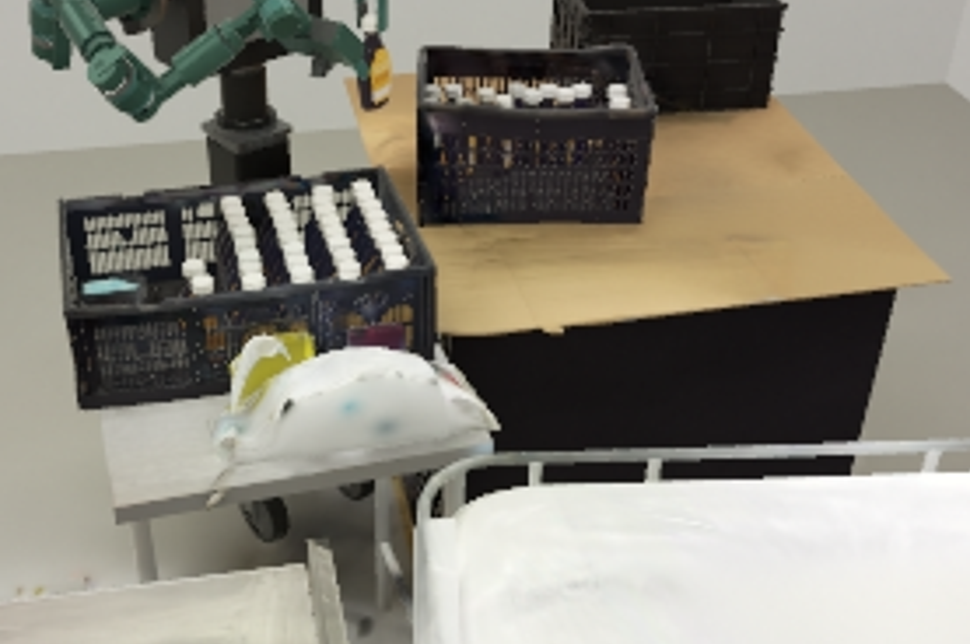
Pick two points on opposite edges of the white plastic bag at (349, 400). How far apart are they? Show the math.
Physical size ≈ 16.4 cm
Edge pixels: (343, 350), (356, 451)
Apparent size = √((356 − 343)² + (451 − 350)²) = 102 px
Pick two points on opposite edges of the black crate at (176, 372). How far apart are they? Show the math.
Physical size ≈ 68.4 cm
Edge pixels: (63, 306), (433, 265)
Apparent size = √((433 − 63)² + (306 − 265)²) = 372 px
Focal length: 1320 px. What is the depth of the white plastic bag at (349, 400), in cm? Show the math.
Distance from the camera = focal length × physical size / apparent size = 1320 × 16.4 / 102 = 212.2 cm
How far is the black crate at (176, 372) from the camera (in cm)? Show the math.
Distance from the camera = focal length × physical size / apparent size = 1320 × 68.4 / 372 = 242.7 cm
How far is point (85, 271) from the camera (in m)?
2.54
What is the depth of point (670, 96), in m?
3.12
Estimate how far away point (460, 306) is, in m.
2.48
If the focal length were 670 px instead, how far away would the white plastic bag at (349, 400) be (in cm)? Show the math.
Distance from the camera = focal length × physical size / apparent size = 670 × 16.4 / 102 = 107.7 cm
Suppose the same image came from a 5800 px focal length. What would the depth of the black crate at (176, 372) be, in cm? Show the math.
Distance from the camera = focal length × physical size / apparent size = 5800 × 68.4 / 372 = 1066.5 cm
